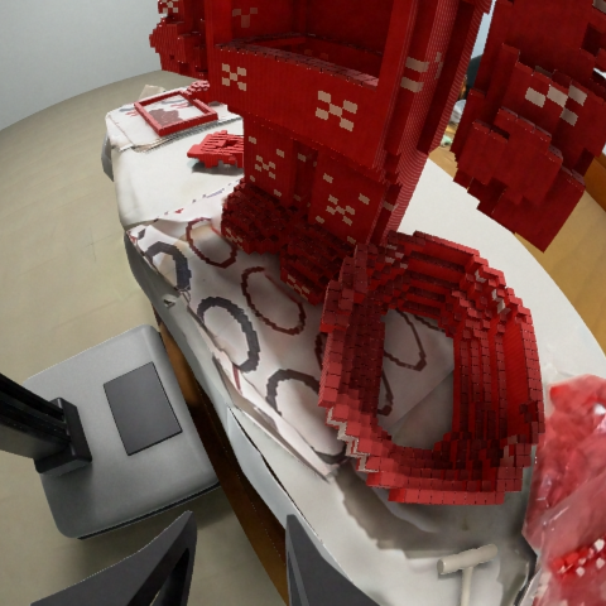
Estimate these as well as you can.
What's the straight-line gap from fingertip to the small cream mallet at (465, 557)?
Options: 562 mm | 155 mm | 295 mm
155 mm
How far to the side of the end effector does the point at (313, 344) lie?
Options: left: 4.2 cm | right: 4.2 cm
right: 4.2 cm
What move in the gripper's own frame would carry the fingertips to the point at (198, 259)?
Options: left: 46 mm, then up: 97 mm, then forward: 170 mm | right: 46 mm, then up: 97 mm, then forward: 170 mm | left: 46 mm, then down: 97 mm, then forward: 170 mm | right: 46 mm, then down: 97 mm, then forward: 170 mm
left: 46 mm, then up: 97 mm, then forward: 170 mm
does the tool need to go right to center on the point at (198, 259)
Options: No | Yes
No
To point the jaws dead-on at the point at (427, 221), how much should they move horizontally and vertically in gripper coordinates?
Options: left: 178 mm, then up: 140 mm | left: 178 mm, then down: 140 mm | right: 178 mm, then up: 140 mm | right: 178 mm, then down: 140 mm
right: 178 mm, then up: 140 mm
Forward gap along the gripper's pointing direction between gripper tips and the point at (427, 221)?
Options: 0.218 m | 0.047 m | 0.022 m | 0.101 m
0.218 m
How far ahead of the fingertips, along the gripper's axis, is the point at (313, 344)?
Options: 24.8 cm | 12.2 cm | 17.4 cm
12.2 cm
